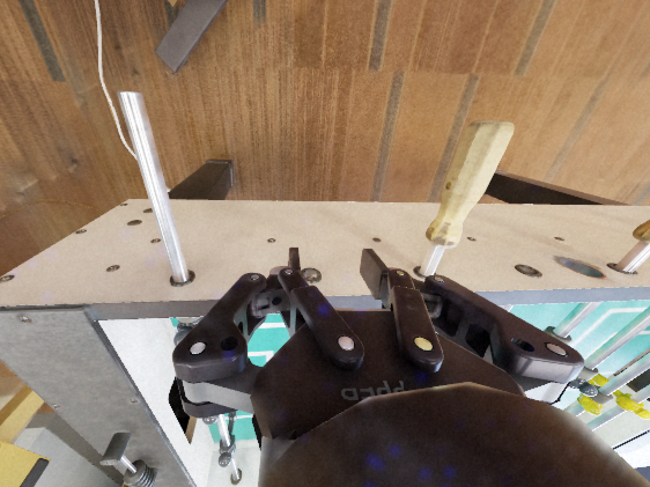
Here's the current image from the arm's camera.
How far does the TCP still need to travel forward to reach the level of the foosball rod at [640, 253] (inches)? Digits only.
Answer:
4.0
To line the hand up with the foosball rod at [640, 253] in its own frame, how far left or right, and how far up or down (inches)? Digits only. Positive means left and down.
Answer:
-17.1, 1.9
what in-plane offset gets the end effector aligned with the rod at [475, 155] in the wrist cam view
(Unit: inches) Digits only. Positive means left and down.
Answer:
-5.4, -3.0
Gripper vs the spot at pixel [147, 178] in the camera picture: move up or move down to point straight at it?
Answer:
up
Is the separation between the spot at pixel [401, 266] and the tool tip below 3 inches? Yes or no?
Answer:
No.
